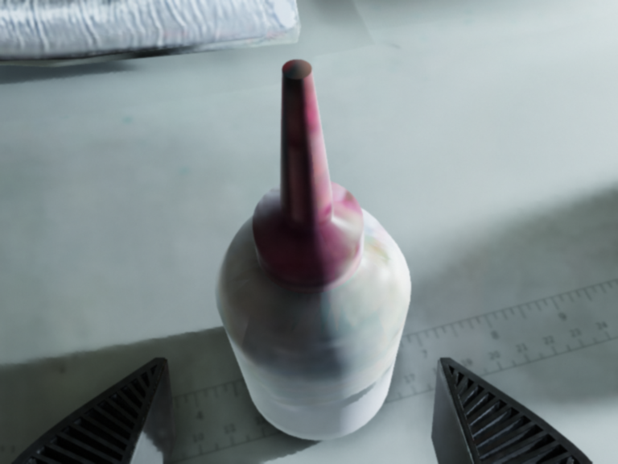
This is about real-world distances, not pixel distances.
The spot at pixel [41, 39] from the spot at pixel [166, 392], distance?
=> 16.0 cm
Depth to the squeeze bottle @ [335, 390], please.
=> 15.5 cm
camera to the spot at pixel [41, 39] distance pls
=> 24.8 cm
